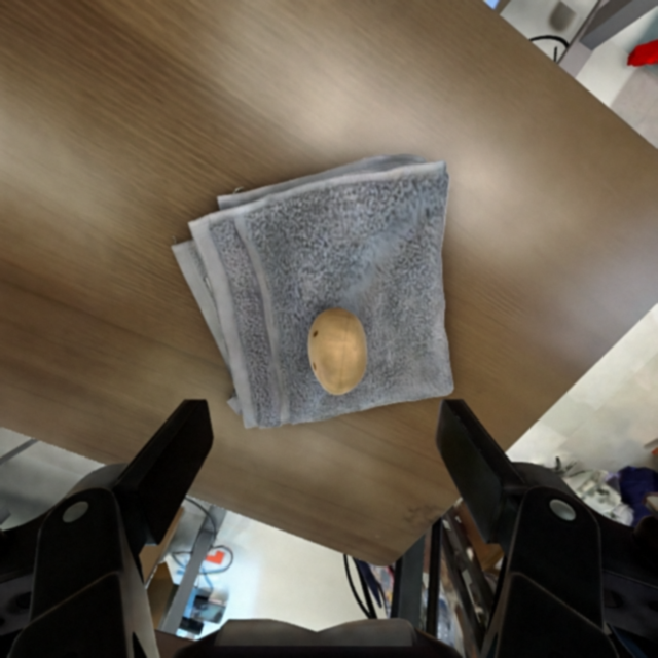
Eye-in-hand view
Q: Which one's closer to my fingers, the round spotted toy seen at (334, 362) or the grey towel seen at (294, 260)?
A: round spotted toy
Q: Does the end effector need a leftward or rightward shift to align with point (499, 330)?
A: right
Q: Would the gripper have to move left or right to meet point (4, 16)?
A: left
Q: Is point (112, 26) on the gripper's right or left side?
A: left
Q: Tell me the distance from the viewpoint to point (112, 26). Give it in inches. Digits only.
A: 6.0
Q: I'm the arm. In my wrist camera, how far is point (112, 26) above or below where I'm pointing? Give it in inches. Digits only. Count down as positive.
A: -6.9
